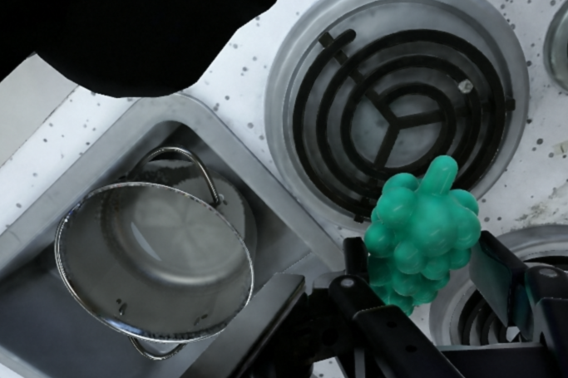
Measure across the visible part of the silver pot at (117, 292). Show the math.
Real span ≈ 13.5 cm
Opposite edges: (97, 318), (231, 184)
Span in pixels = √((231 - 97)² + (318 - 184)²) = 190 px
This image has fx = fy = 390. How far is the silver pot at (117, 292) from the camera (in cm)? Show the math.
Distance = focal length · real span / span in pixels = 390 · 13.5 / 190 = 27.7 cm
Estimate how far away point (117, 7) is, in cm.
2.4
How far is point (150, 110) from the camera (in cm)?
20.1
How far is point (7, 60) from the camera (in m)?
0.024
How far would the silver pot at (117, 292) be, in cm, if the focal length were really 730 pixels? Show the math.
Distance = focal length · real span / span in pixels = 730 · 13.5 / 190 = 51.9 cm
